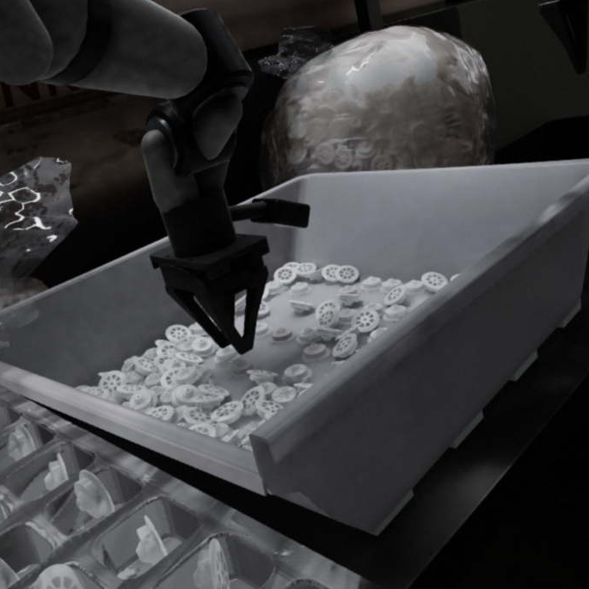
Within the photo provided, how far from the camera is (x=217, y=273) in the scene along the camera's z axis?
0.542 m

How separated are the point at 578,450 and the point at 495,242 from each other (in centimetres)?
73.0

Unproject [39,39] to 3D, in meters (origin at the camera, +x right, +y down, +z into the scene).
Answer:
(-0.105, -0.105, 0.276)

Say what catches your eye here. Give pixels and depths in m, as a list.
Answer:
- loose wheel (295, 374): 0.593 m
- single heaped wheel (228, 414): 0.551 m

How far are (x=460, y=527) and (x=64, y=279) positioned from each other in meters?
0.605

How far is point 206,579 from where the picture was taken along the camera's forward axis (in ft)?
0.900

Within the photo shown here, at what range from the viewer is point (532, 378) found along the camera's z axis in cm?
53.5

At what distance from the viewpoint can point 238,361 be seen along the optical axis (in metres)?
0.634

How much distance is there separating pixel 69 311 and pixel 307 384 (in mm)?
253

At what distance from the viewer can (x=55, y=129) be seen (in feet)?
2.681

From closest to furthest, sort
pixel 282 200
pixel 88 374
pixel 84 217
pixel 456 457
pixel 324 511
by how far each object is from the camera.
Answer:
pixel 324 511 → pixel 456 457 → pixel 282 200 → pixel 88 374 → pixel 84 217

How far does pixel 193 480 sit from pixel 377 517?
0.542 feet

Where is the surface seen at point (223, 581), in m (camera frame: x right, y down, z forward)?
(-0.029, 0.120, 0.283)

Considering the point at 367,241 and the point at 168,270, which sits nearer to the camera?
the point at 168,270

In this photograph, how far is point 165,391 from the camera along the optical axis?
2.002ft

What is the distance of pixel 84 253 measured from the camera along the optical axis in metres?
0.859

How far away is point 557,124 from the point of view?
1.700m

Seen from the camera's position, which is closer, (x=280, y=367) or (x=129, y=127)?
(x=280, y=367)
